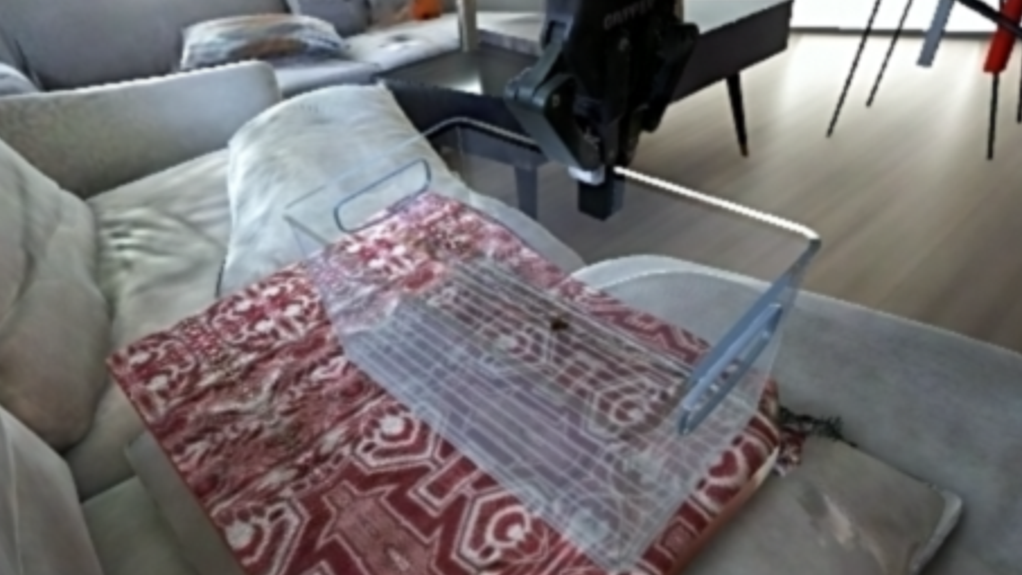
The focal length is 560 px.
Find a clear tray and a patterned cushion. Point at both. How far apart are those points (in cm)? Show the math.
Clear tray: pixel (585, 343), depth ≈ 39.0 cm
Patterned cushion: pixel (305, 32), depth ≈ 169.4 cm
Difference in the image plane ≈ 107.1 cm
Depth difference = 169.4 − 39.0 = 130.4 cm
Distance = √(difference in the image plane² + depth difference²) = √(107.1² + 130.4²) = 168.7 cm
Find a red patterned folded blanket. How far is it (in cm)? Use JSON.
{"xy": [436, 567], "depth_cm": 29.1}
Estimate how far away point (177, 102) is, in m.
1.234
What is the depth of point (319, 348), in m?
0.419
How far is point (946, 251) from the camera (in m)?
1.305
